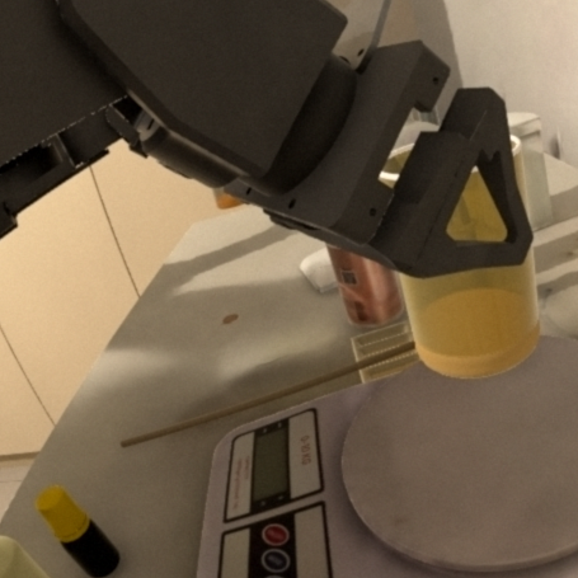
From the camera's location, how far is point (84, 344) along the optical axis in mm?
1456

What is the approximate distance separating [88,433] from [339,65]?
35.3 centimetres

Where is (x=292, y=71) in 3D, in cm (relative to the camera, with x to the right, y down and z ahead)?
(0.0, -6.0, 13.9)

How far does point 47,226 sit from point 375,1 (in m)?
1.332

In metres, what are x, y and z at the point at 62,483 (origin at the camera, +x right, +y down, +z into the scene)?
(-0.168, 0.142, 0.345)

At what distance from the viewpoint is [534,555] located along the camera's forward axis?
0.156m

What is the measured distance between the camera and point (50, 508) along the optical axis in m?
0.236

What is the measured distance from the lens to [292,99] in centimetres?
14.1

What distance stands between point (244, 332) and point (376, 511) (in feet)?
0.958

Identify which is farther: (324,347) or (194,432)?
(324,347)

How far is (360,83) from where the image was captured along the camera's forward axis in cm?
16.3

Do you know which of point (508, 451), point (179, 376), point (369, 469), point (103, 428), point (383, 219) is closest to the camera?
point (383, 219)

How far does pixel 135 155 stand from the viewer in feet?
4.006

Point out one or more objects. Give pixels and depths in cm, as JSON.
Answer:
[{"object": "digital kitchen scale", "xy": [457, 471], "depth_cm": 20.7}]

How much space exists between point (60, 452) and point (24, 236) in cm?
112.6

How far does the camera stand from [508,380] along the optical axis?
0.245 metres

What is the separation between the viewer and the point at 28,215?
1.305 meters

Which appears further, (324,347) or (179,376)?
(179,376)
